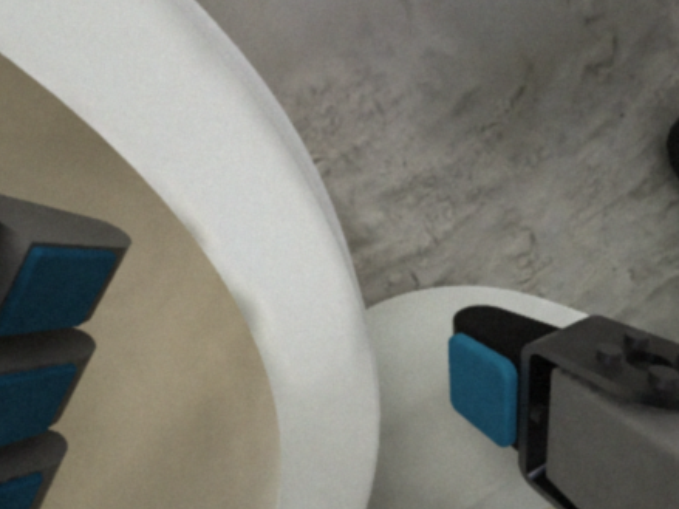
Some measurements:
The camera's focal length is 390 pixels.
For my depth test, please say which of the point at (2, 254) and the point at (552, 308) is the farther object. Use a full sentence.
Of the two, the point at (2, 254) and the point at (552, 308), the farther is the point at (552, 308).

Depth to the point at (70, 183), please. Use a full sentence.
The z-distance from the camera to the point at (70, 183) is 182 mm.

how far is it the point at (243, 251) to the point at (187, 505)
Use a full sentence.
The 3D distance between the point at (243, 251) and the point at (187, 505) comes to 130 mm.

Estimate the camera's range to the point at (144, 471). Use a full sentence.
The estimated depth of the point at (144, 471) from the camera is 168 mm.

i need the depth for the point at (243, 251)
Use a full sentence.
From where the picture was taken, the point at (243, 251) is about 62 mm away.

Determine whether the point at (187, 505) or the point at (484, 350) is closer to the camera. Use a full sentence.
Of the point at (187, 505) and the point at (484, 350), nearest the camera position is the point at (484, 350).

